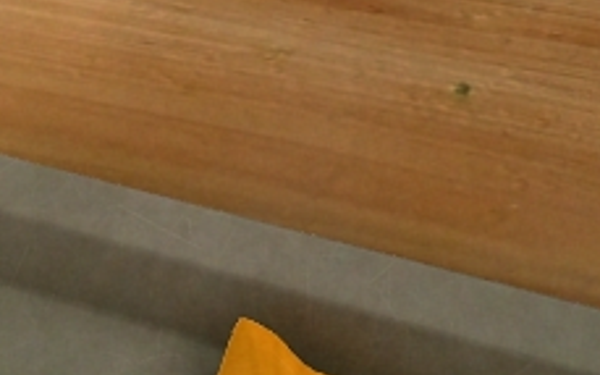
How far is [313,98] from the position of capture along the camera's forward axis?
0.141m

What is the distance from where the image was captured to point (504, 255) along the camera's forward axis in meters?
0.123

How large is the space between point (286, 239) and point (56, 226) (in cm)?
3.9

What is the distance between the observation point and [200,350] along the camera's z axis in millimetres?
111

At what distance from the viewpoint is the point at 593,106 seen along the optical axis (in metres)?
0.142

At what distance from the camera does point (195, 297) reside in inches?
4.30

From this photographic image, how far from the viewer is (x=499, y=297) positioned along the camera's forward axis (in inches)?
4.17

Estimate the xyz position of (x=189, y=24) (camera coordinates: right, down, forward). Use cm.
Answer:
(-2.7, -3.9, 15.2)

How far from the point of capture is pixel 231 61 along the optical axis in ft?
0.481

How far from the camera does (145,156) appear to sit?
0.434ft

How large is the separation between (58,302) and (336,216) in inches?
2.07

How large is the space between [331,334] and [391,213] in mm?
30

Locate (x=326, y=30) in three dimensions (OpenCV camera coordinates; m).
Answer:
(0.006, -0.038, 0.152)

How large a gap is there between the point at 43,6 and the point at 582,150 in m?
0.128

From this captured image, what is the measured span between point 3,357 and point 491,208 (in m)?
0.091

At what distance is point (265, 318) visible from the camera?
4.24 inches

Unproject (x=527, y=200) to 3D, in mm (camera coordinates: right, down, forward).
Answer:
(44, 2, 129)
